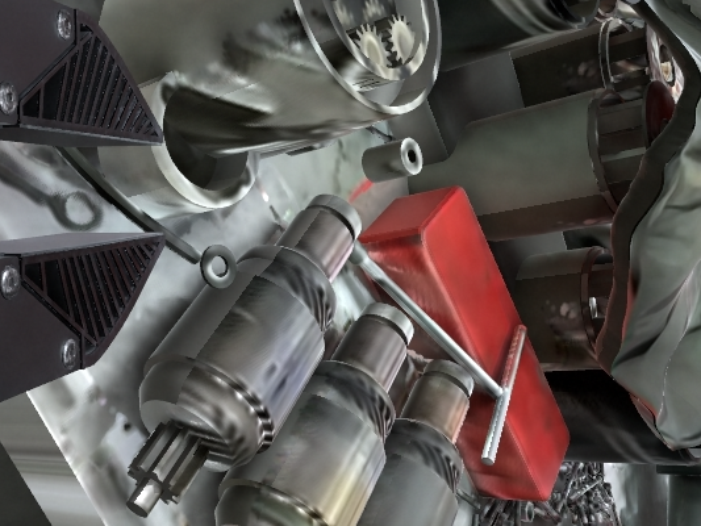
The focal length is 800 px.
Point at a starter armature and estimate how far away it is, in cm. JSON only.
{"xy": [230, 366], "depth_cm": 29.0}
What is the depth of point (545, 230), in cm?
46.4
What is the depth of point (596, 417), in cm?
52.2
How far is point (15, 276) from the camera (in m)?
0.137
